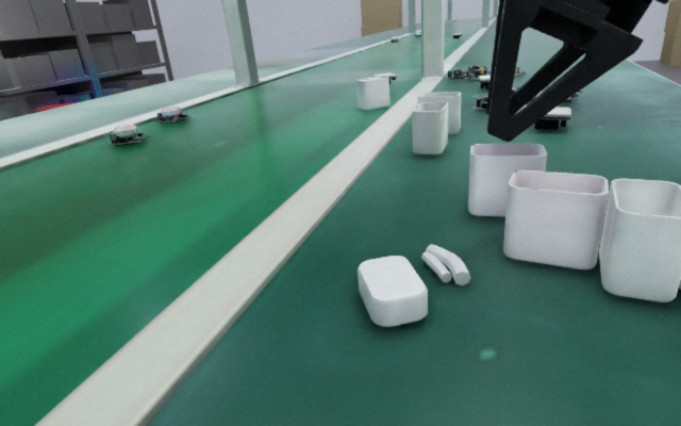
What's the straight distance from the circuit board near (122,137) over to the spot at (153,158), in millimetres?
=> 98 mm
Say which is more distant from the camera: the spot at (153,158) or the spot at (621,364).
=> the spot at (153,158)
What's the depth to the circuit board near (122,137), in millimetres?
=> 574 mm
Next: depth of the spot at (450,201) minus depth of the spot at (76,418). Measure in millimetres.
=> 162 mm
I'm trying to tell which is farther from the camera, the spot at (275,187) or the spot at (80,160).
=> the spot at (80,160)
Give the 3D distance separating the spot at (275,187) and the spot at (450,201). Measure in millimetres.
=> 150 mm
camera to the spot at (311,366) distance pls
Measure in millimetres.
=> 181 mm
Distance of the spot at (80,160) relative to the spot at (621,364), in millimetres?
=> 567 mm
